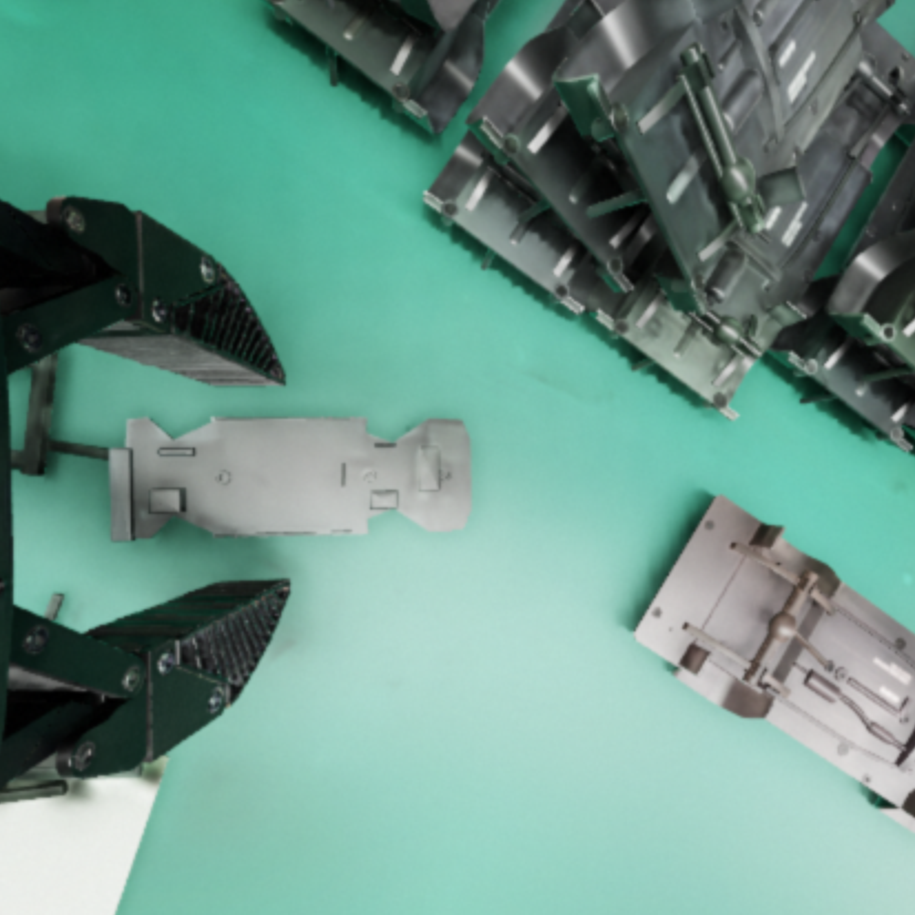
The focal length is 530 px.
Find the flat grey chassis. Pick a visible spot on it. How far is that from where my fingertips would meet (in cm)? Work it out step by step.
Where the fingertips would meet: pixel (255, 482), depth ≈ 19.1 cm
Flat grey chassis: pixel (428, 481), depth ≈ 21.2 cm
Forward = object depth - fingertip depth = 21.2 - 19.1 = 2.1 cm
Right of the fingertips ≈ 5.8 cm
Down from the fingertips ≈ 0.0 cm
Distance = √(forward² + right² + down²) = √(2.1² + 5.8² + 0.0²) = 6.2 cm
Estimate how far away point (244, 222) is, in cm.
20.6
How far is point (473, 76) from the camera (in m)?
0.214
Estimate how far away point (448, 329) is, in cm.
22.0
